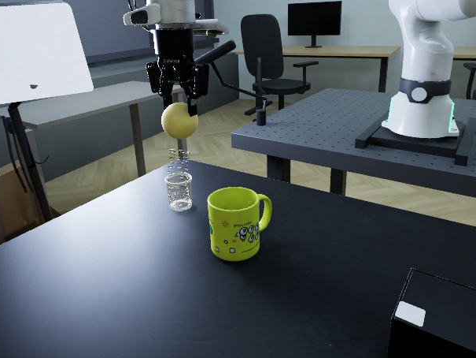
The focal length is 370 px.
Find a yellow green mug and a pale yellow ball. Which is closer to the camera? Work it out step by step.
Yellow green mug: at (230, 211), depth ≈ 58.0 cm
Pale yellow ball: at (171, 120), depth ≈ 72.1 cm
Depths: 58.0 < 72.1
Answer: yellow green mug
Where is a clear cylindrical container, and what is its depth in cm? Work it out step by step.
Position in the image: (178, 202)
Opposite edges: (178, 172), (178, 211)
Span in the image = 211 − 172 = 39 px
True span ≈ 8.3 cm
Depth = focal length × true span / span in the image = 370 × 8.3 / 39 = 78.7 cm
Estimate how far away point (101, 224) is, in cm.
74.1
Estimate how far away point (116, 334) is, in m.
0.480
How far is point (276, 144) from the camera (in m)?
1.072
